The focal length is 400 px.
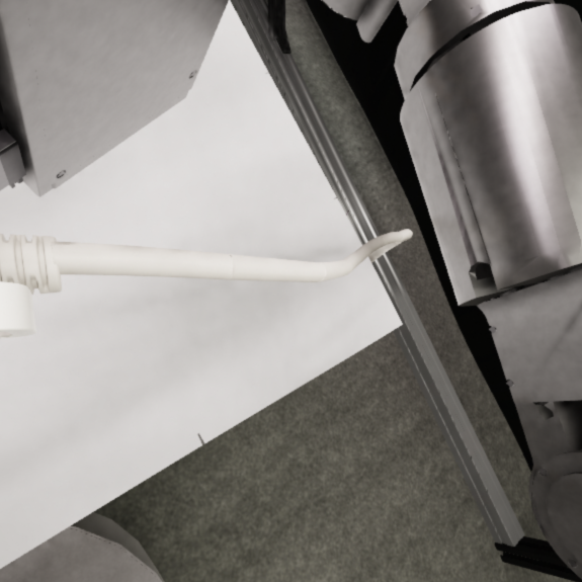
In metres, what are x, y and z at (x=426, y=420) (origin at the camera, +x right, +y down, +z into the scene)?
(0.394, 0.394, 1.160)

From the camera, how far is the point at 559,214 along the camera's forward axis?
0.489 feet

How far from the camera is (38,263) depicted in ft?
0.264

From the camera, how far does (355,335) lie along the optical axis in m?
0.332

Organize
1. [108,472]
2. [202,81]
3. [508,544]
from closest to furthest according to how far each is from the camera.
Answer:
[108,472], [202,81], [508,544]

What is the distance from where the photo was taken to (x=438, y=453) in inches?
44.81

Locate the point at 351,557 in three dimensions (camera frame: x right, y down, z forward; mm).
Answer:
(148, 661, 910)

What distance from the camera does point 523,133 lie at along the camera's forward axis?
0.156 m

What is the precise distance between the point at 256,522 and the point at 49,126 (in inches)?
36.28

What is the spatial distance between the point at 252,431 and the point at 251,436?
12mm

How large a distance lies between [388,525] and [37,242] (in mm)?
1141

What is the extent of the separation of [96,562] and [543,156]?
0.620 m

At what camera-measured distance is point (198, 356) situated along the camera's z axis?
26.9 centimetres

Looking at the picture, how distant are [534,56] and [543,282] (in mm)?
80

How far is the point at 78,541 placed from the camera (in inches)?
18.63

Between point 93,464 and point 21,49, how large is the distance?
206 millimetres

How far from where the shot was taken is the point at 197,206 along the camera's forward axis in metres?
0.310

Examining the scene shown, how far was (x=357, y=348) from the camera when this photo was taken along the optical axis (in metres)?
0.329

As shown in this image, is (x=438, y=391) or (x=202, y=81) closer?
(x=202, y=81)

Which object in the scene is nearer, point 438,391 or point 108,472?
point 108,472

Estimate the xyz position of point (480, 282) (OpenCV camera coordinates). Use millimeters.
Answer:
(77, -1, 172)

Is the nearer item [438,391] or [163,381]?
[163,381]

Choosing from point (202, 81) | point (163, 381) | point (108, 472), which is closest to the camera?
point (108, 472)
